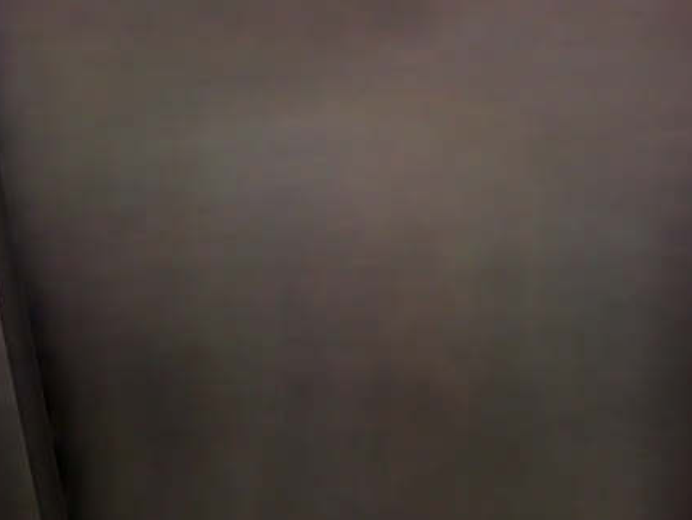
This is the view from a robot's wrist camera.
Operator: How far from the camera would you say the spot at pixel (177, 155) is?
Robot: 0.145 metres
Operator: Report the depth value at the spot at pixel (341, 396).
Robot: 0.156 metres
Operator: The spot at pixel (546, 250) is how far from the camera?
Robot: 0.149 metres
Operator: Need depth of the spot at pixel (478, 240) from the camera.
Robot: 0.148 metres
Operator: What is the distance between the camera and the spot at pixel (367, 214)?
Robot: 0.147 metres
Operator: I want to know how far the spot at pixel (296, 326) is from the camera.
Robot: 0.152 metres
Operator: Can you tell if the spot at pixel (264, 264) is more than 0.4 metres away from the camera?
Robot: no
